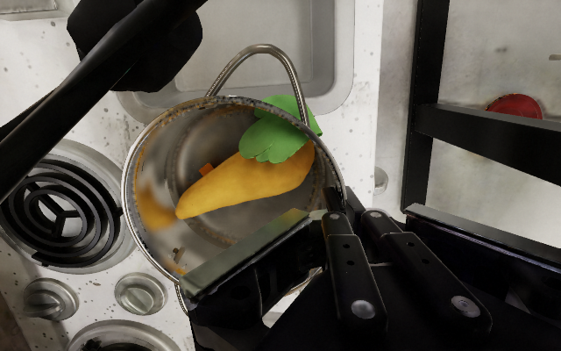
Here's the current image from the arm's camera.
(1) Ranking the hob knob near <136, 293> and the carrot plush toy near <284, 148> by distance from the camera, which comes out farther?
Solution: The hob knob.
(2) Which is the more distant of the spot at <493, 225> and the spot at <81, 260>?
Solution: The spot at <493, 225>.
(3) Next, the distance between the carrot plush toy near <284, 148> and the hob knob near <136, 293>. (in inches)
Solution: About 9.1 inches.
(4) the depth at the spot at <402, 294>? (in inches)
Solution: About 3.2 inches.
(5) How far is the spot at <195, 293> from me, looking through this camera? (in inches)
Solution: About 3.0 inches.
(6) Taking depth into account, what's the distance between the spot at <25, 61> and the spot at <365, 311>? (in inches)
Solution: About 11.2 inches.
